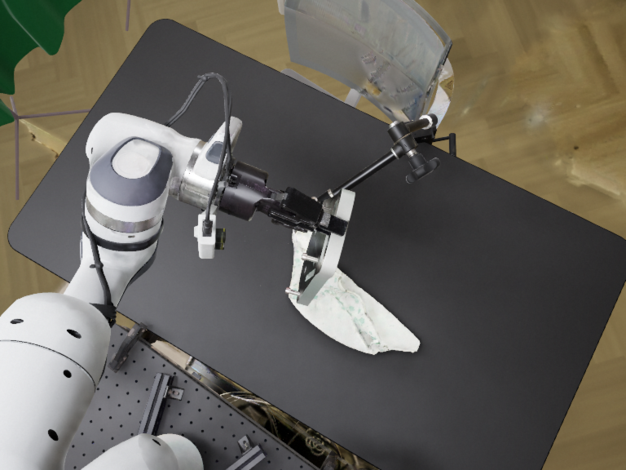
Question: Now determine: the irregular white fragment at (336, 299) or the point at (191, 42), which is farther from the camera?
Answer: the point at (191, 42)

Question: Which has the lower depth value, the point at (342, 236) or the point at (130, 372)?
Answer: the point at (342, 236)

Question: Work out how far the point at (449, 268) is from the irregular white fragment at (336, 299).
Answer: 0.26 m

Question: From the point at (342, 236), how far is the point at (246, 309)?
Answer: 0.53 m

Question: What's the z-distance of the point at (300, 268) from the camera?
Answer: 1.27 m

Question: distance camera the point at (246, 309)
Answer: 1.26 m

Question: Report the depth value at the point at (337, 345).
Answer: 1.23 m

